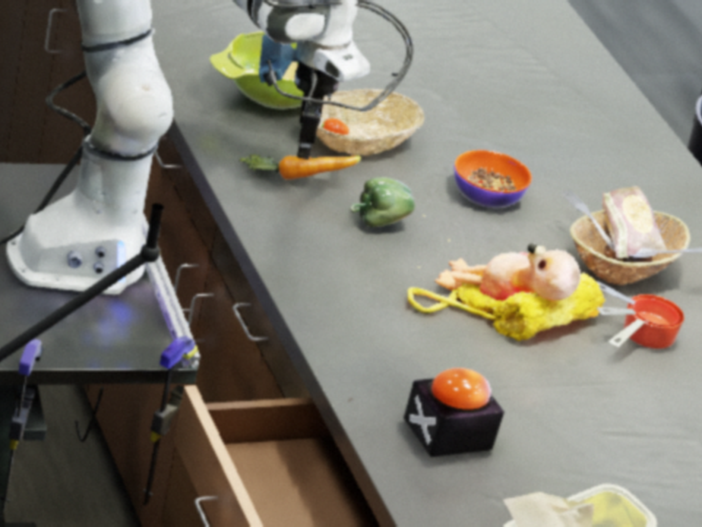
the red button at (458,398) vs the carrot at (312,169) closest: The red button
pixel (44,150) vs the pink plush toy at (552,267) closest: The pink plush toy at (552,267)
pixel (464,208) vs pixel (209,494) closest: Pixel (209,494)
